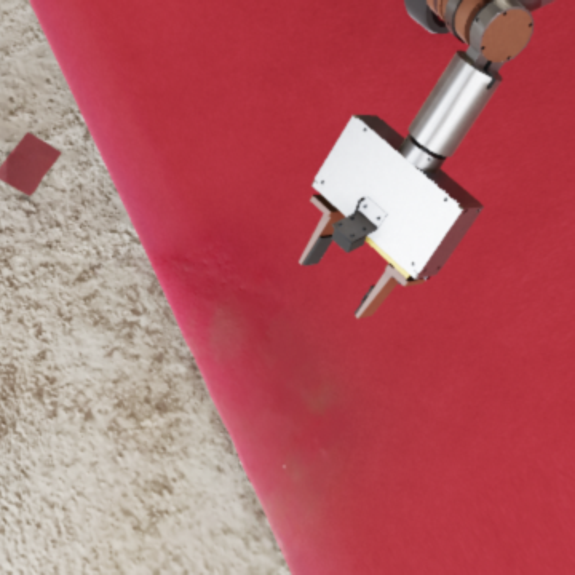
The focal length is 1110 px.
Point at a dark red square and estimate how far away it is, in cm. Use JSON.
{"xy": [39, 157], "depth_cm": 159.5}
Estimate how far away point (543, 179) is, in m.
1.520
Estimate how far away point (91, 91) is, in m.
1.638
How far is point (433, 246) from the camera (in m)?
1.008
